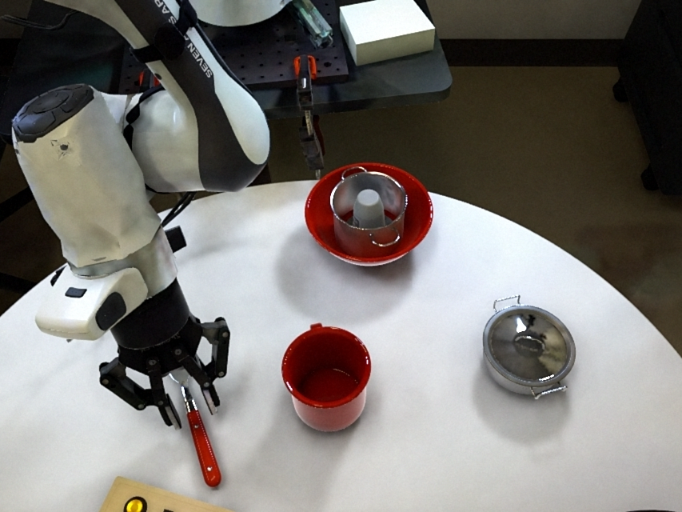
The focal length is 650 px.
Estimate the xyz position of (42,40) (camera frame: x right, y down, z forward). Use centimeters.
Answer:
(-43.4, -31.4, 95.2)

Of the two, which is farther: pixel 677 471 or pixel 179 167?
pixel 677 471

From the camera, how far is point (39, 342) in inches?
30.80

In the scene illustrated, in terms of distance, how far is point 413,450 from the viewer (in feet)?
2.267

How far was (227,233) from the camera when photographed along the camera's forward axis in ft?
2.860

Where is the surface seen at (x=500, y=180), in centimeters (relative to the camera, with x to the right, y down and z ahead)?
(46.9, -22.1, 190.1)

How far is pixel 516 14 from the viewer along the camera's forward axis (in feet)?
6.756

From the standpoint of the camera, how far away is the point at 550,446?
2.260 ft

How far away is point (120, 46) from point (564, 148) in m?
1.437

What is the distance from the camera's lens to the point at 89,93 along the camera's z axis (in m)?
0.520

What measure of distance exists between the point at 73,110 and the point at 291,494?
1.386 ft

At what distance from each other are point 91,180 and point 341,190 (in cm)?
37.3

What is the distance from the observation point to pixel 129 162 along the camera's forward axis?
21.36 inches

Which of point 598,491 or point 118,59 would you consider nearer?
point 598,491

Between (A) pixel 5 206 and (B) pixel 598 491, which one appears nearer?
(B) pixel 598 491

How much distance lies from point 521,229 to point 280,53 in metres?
0.406

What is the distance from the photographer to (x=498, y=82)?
7.078 ft

